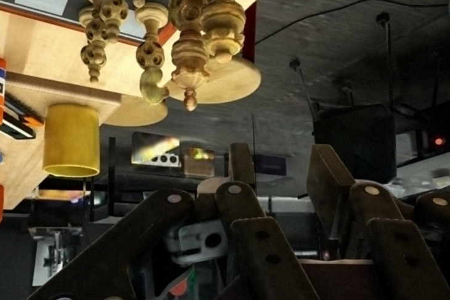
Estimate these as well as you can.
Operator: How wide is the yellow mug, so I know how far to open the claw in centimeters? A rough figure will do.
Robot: 8 cm
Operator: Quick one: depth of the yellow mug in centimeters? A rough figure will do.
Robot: 63 cm
